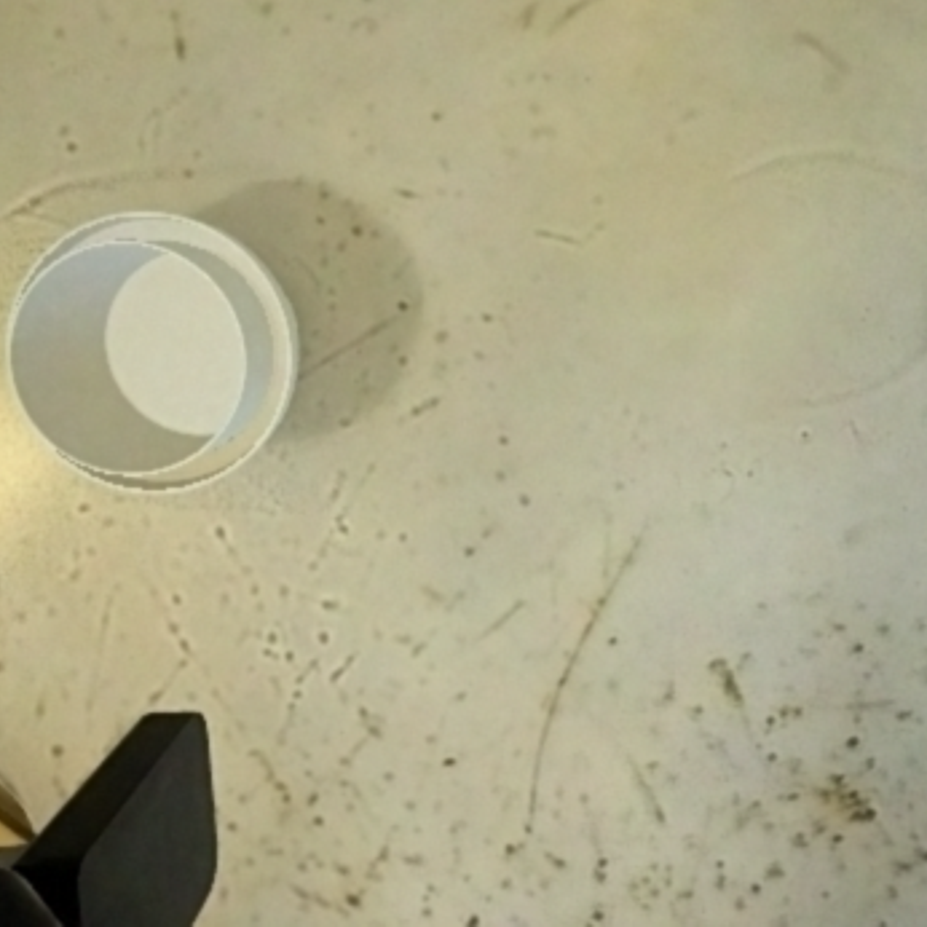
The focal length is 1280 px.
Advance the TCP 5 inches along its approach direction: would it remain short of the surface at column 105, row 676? yes
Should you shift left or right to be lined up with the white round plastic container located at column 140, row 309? left
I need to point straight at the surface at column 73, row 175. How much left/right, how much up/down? 5.9 inches to the left, then 2.9 inches up
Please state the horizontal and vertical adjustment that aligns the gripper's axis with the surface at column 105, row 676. 5.8 inches to the left, then 3.0 inches down
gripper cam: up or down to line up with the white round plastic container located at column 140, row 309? up
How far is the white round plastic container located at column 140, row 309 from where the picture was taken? 14.7 inches
